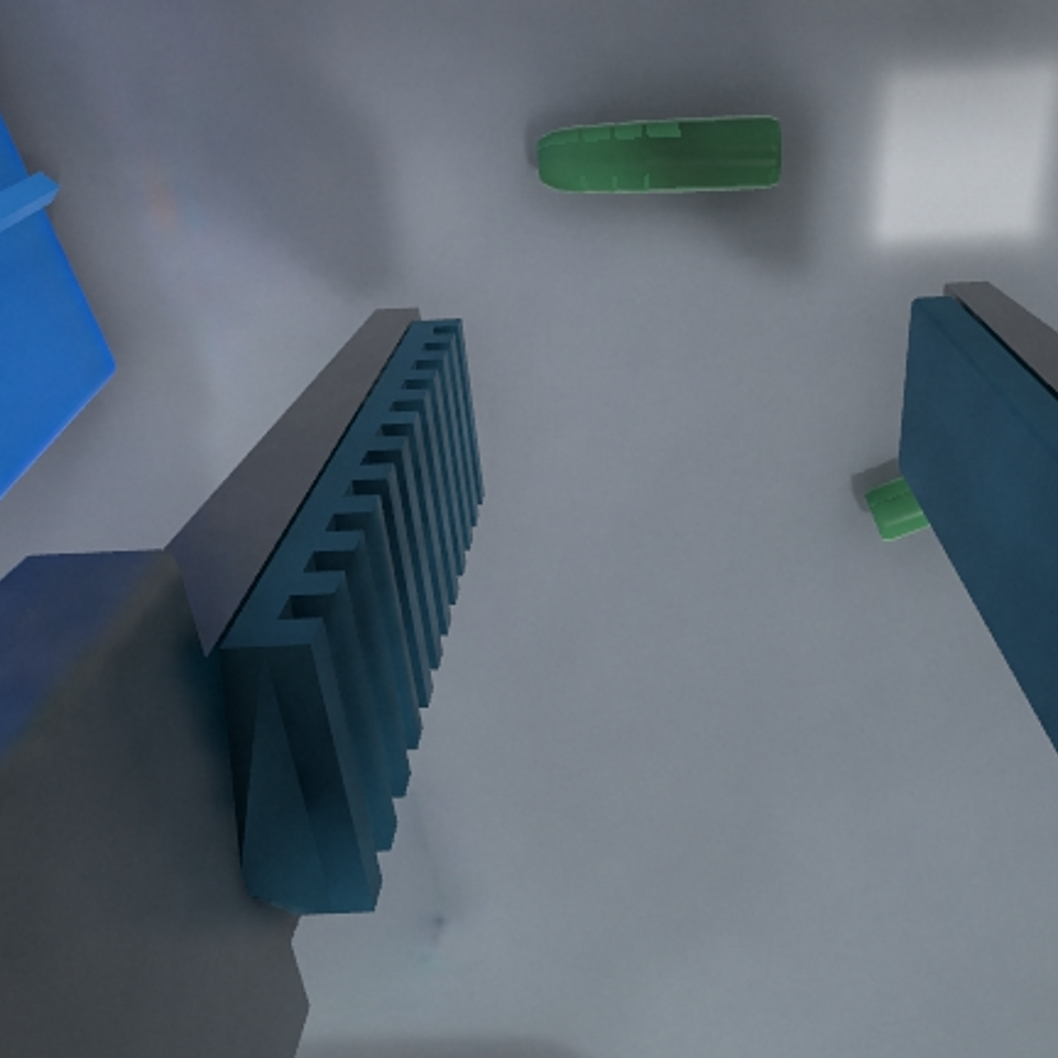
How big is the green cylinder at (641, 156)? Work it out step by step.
Real size ≈ 2.4 cm
Edge pixels: (539, 161), (780, 151)
Size in the image = √((780 − 539)² + (161 − 151)²) = 241 px
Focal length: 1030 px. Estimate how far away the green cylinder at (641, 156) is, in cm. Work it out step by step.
Distance from the camera = focal length × real size / size in the image = 1030 × 2.4 / 241 = 10.3 cm
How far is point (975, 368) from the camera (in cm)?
6.9
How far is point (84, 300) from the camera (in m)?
0.113
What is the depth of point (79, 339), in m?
0.111
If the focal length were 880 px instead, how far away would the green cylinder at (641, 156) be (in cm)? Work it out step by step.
Distance from the camera = focal length × real size / size in the image = 880 × 2.4 / 241 = 8.8 cm
